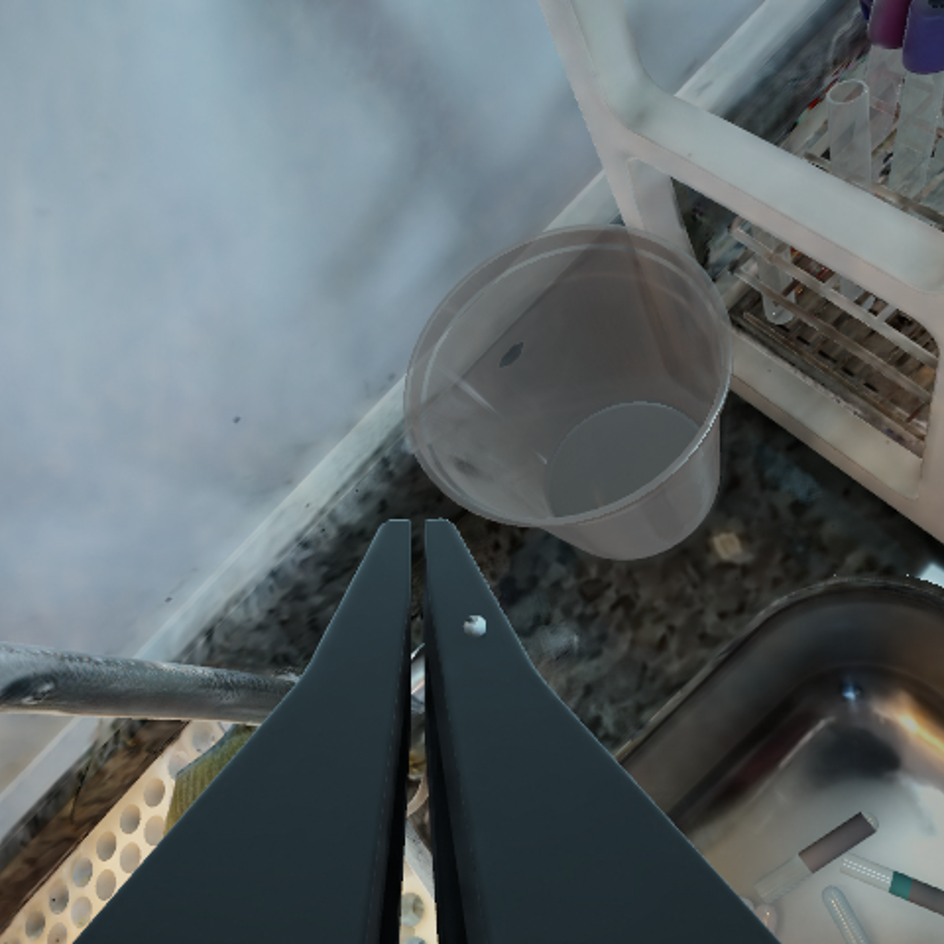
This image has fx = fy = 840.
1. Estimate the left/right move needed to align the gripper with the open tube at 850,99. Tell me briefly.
For the open tube at 850,99: 14.2 cm to the right.
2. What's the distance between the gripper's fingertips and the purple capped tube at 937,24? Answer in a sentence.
It's 25.6 cm.
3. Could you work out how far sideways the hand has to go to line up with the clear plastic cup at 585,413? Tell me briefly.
Approximately 8.4 cm to the right.
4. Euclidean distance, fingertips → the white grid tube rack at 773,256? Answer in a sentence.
It's 25.3 cm.
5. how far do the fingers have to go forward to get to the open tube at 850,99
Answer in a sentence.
The open tube at 850,99 is 21.6 cm ahead.
